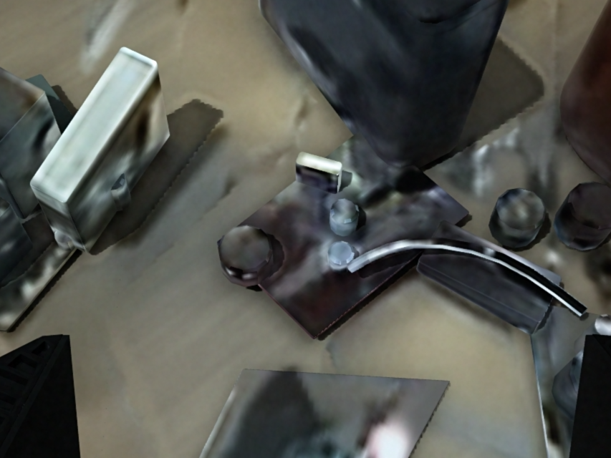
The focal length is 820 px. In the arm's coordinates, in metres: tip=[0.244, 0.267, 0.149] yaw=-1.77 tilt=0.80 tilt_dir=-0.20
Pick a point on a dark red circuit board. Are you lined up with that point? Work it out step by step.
Dark red circuit board: pixel (296, 250)
Spot straight below the gripper: (307, 456)
Gap right in the image ~ -0.003 m
Gap up in the image ~ 0.059 m
Image right, in the arm's axes = (cos(yaw), sin(yaw)) = (cos(-1.77), sin(-1.77)) = (-0.198, -0.980)
Image up, in the arm's axes = (-sin(yaw), cos(yaw)) = (0.980, -0.198)
Move = gap right * image right + gap up * image up = -0.003 * (-0.198, -0.980) + 0.059 * (0.980, -0.198) = (0.058, -0.009) m
New position = tip + move = (0.244, 0.267) + (0.058, -0.009) = (0.302, 0.258) m
Length of the move = sqrt(0.058**2 + (-0.009)**2) = 0.059 m
Lined up (within 0.02 m)? 0.059 >= 0.02, so no
